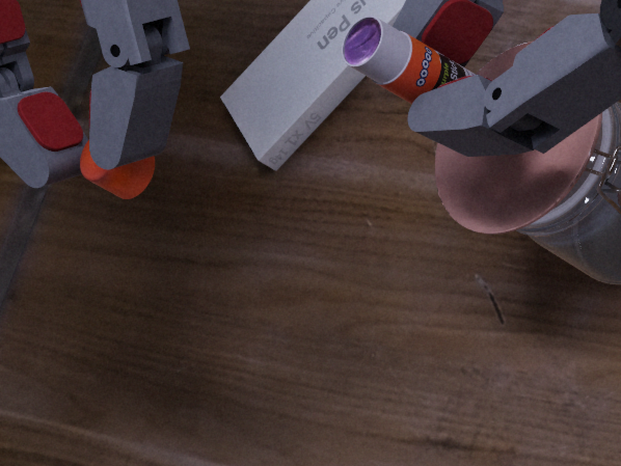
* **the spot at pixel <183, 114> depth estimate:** 2.13 m
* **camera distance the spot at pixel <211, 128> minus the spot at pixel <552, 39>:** 0.43 m
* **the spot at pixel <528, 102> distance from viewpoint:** 1.68 m
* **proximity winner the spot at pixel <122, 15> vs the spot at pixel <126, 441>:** the spot at pixel <122, 15>
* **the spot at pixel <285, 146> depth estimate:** 2.05 m
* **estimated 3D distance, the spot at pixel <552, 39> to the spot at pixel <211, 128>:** 0.46 m
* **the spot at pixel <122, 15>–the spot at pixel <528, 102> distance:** 0.20 m
